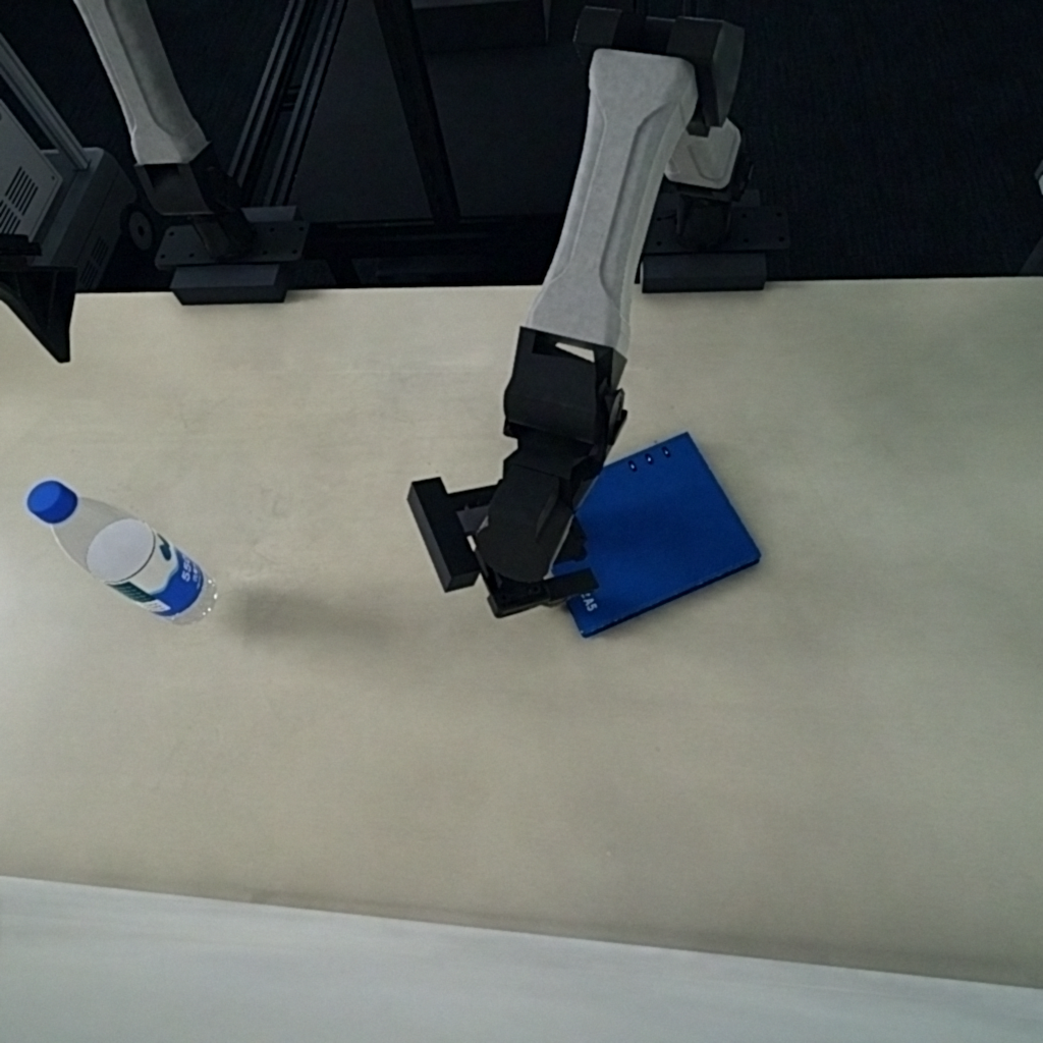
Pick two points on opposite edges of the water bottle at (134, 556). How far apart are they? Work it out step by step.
Actual span ~ 6.2 cm
Edge pixels: (112, 588), (154, 529)
Span in pixels = sqrt((154 - 112)**2 + (588 - 529)**2) = 72 px
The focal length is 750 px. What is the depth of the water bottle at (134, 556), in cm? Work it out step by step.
Distance = focal length * actual span / span in pixels = 750 * 6.2 / 72 = 64.6 cm
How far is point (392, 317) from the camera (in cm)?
92.6
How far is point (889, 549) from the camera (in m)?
0.718
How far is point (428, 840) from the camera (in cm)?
64.9
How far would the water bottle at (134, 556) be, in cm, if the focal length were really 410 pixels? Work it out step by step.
Distance = focal length * actual span / span in pixels = 410 * 6.2 / 72 = 35.3 cm
